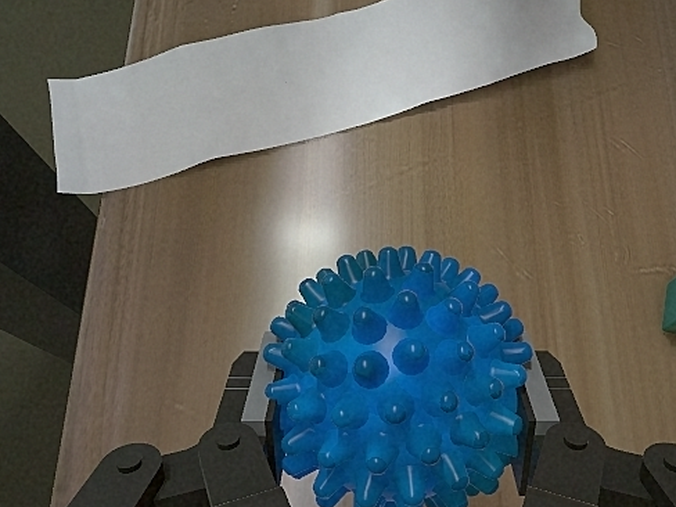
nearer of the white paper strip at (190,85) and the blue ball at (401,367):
blue ball
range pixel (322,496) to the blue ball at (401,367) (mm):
34
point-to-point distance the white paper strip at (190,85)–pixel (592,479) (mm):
329
